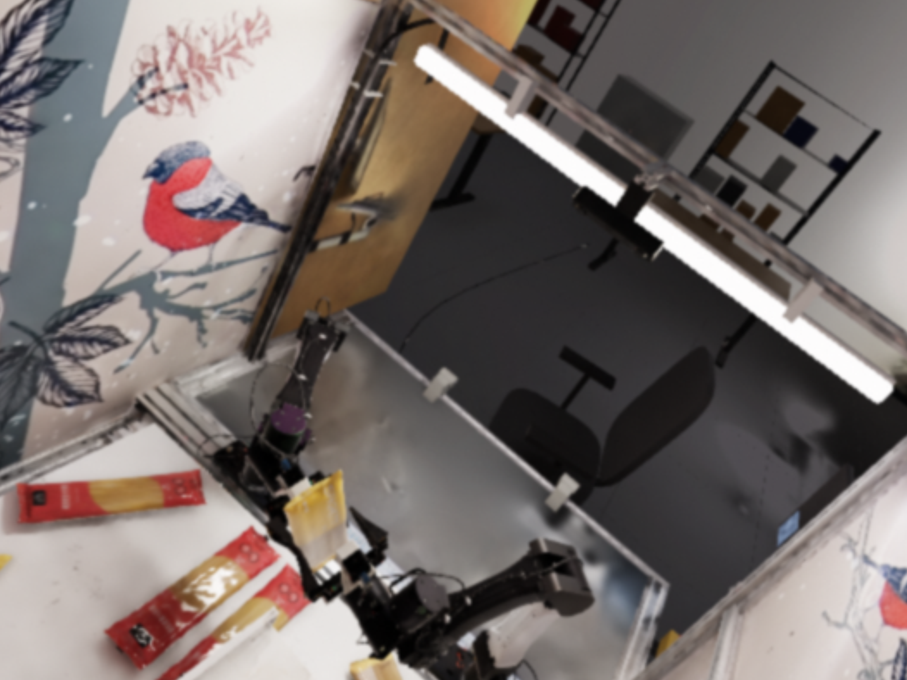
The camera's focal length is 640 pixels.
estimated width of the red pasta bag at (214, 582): 8.2 centimetres.
